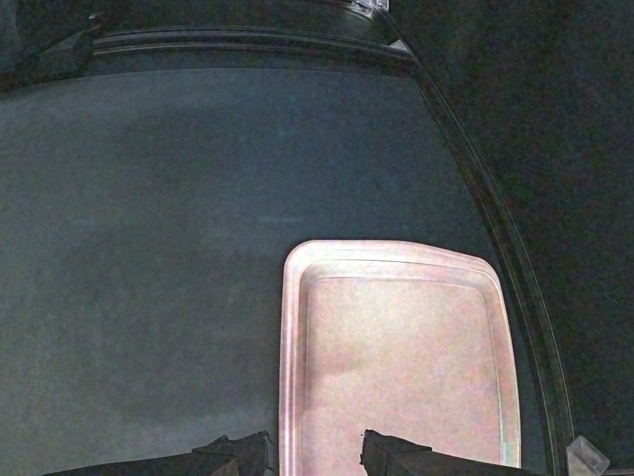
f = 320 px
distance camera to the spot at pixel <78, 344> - 125 mm
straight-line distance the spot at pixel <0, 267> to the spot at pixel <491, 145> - 402 mm
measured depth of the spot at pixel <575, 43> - 144 mm
